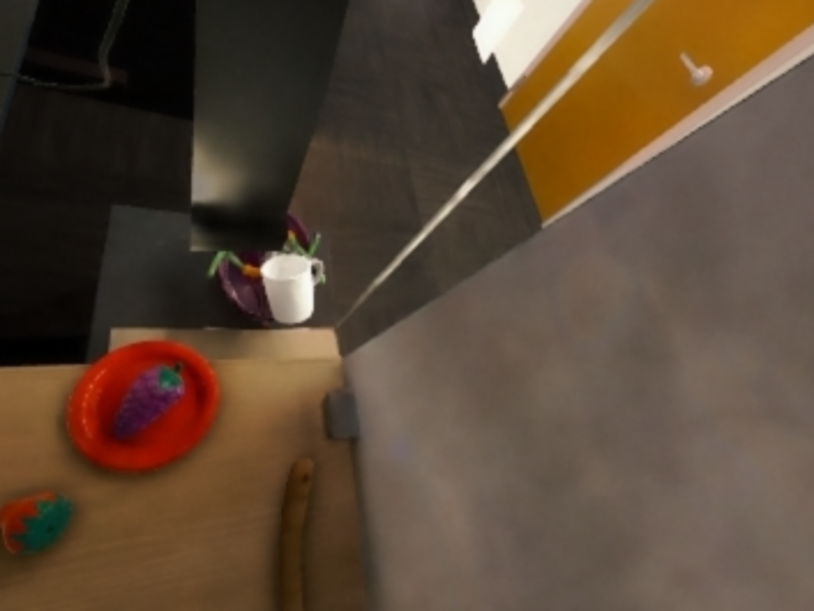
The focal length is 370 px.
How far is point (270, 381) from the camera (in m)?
0.471
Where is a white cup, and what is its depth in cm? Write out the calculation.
Position in the image: (282, 287)
Opposite edges: (291, 255), (291, 322)
Span in pixels = 322 − 255 = 67 px
True span ≈ 10.6 cm
Distance from the camera = focal length × true span ÷ span in pixels = 370 × 10.6 ÷ 67 = 58.5 cm
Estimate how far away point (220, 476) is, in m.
0.407
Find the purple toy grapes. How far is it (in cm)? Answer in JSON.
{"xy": [134, 409], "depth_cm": 36.8}
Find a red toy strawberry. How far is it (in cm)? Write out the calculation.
Position in the image: (38, 529)
Opposite edges: (32, 498), (42, 548)
Span in pixels = √((42 − 32)² + (548 − 498)²) = 51 px
True span ≈ 4.4 cm
Distance from the camera = focal length × true span ÷ span in pixels = 370 × 4.4 ÷ 51 = 31.9 cm
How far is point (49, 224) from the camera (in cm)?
110.8
